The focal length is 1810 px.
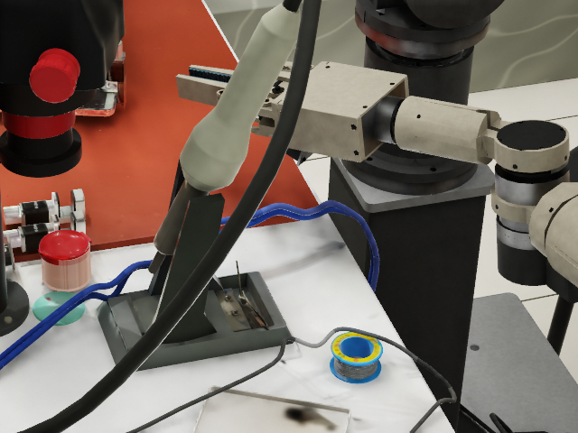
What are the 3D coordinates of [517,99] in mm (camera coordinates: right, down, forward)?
(403, -207, 3200)

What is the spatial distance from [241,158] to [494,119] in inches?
8.22

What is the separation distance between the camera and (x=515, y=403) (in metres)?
2.078

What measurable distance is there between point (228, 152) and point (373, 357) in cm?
20.1

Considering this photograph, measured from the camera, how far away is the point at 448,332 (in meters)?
1.819

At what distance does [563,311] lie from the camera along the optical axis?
7.522 feet

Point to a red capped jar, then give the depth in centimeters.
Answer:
[69, 269], 145.7 centimeters

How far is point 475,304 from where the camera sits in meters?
2.225

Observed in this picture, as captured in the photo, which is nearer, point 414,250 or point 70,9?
point 70,9

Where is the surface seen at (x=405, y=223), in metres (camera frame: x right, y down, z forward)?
(0.111, 0.006, 1.718)

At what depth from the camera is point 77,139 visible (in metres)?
1.417

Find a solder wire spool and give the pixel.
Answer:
(358, 345)

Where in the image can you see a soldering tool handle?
(265, 58)

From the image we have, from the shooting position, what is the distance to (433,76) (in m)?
1.641

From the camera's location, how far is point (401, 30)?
160.4cm

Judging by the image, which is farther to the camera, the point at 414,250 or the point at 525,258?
the point at 414,250

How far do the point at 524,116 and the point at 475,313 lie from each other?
1.004 meters

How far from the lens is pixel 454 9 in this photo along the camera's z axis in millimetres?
1574

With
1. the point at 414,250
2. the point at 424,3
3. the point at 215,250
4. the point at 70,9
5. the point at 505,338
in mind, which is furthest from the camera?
the point at 505,338

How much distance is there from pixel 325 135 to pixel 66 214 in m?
0.249
